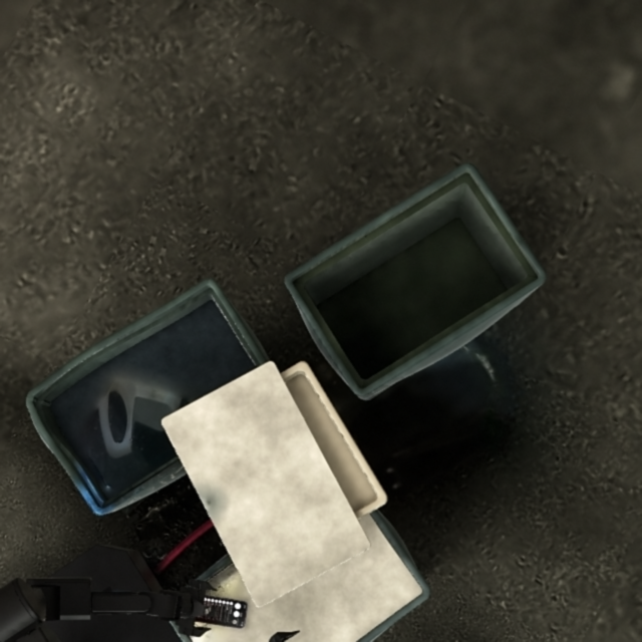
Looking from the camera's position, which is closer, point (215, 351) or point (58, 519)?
point (215, 351)

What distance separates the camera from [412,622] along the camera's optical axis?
455.4 cm

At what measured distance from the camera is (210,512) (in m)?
4.087

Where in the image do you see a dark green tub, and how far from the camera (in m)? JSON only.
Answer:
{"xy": [363, 281], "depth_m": 4.677}

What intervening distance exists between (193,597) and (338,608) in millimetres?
392

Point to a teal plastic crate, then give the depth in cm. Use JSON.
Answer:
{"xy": [379, 520], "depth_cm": 417.3}

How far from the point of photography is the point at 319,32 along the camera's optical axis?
4.827 meters

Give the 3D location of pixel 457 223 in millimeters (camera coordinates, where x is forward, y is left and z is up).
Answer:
(4689, -413, 295)

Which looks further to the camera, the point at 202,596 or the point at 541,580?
the point at 541,580

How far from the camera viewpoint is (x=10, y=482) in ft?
15.318

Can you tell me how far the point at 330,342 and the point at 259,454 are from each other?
15.41 inches

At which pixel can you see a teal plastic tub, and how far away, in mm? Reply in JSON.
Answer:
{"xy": [144, 325], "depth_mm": 4298}

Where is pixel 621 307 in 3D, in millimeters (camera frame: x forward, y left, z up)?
(4659, -901, 41)

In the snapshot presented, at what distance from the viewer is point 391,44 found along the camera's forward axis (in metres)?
4.810

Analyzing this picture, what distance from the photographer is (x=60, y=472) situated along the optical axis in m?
4.666

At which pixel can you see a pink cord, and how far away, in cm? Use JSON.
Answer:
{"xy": [168, 560], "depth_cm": 458.6}

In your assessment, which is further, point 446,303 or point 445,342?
point 446,303

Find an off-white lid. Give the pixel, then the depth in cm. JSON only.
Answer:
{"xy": [242, 495], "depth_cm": 408.9}

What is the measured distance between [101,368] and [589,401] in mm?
1441

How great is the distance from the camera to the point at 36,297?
4.747 m

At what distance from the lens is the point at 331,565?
159.52 inches

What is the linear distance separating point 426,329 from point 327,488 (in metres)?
0.762
